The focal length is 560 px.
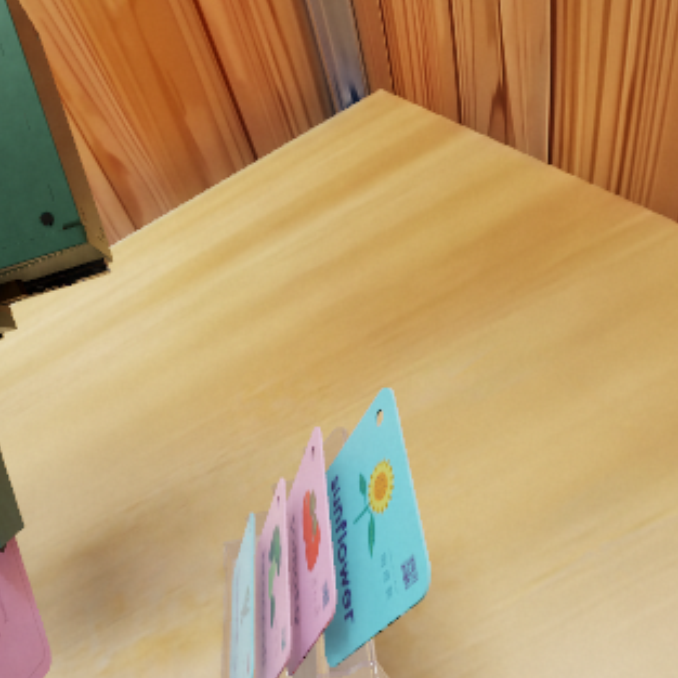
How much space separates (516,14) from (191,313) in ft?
1.13

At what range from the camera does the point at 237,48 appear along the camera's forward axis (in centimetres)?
70.5

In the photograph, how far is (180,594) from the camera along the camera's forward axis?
1.037ft

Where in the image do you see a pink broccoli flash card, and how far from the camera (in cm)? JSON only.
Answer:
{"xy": [271, 583], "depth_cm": 23.2}

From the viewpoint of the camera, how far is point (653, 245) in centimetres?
42.8

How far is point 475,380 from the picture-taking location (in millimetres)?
382

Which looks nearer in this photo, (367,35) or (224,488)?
(224,488)

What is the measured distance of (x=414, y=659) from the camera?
0.26 meters

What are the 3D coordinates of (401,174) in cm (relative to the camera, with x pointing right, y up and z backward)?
(5.5, 15.3, -58.8)

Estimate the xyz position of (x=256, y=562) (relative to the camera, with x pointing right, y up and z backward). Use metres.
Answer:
(-0.044, -0.121, -0.283)

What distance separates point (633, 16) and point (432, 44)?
242 millimetres

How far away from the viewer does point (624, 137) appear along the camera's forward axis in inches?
17.68

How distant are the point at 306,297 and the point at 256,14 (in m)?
0.40

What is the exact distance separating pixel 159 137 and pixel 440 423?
0.54 metres

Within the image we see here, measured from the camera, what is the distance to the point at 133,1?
2.062 ft

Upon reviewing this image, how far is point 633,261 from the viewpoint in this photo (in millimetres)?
422

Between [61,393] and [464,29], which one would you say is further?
[464,29]

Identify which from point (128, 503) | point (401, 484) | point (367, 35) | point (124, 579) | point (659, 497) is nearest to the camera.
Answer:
point (401, 484)
